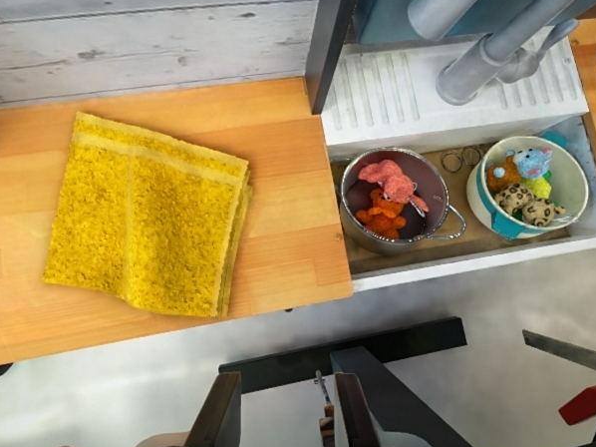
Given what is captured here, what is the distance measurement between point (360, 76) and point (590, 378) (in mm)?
1093

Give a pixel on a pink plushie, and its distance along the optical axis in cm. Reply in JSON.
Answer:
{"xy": [391, 179], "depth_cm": 42.1}

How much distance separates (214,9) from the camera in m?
0.271

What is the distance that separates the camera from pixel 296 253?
37.4cm

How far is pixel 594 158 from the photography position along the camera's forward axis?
42.8 cm

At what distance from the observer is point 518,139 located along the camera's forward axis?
453 mm

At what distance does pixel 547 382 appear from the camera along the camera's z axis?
3.210ft

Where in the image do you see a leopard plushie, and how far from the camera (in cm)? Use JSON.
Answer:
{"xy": [537, 209], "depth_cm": 41.4}

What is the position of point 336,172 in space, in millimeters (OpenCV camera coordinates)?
(53, -72, 493)

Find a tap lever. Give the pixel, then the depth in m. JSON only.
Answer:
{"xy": [561, 34], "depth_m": 0.317}

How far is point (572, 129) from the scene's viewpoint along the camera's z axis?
44.9cm

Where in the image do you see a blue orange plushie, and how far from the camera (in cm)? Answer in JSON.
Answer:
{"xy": [505, 173], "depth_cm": 44.2}

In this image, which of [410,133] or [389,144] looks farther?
[389,144]

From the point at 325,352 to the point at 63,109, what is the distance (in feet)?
2.407

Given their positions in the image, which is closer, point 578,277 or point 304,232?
point 304,232

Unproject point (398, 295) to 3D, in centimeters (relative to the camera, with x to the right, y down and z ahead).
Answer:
(26.5, 18.9, 96.3)

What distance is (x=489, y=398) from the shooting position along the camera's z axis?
0.961 m

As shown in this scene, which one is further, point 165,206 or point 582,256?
point 582,256

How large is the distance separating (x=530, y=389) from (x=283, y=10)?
1.111 meters

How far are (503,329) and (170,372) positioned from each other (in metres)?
0.867

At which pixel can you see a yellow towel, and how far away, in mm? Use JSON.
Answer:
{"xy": [155, 192], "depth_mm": 328}

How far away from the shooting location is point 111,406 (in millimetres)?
878
